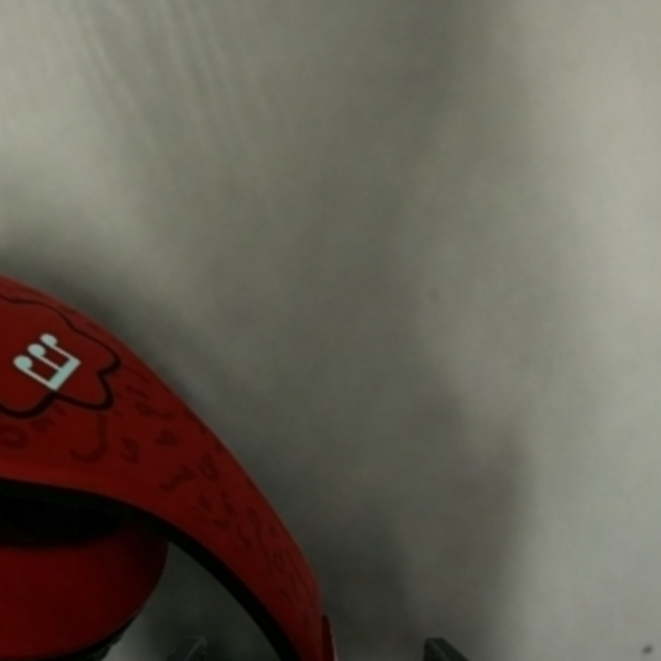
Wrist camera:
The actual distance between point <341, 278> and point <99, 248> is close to 0.060 metres.
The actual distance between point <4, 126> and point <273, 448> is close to 0.111 metres.
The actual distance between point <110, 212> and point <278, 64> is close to 0.054 metres.
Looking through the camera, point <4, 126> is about 0.125 metres away.
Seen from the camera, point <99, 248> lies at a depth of 0.131 metres.
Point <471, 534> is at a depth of 0.145 metres.
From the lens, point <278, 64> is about 0.124 metres away.
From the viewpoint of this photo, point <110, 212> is 0.130 metres away.
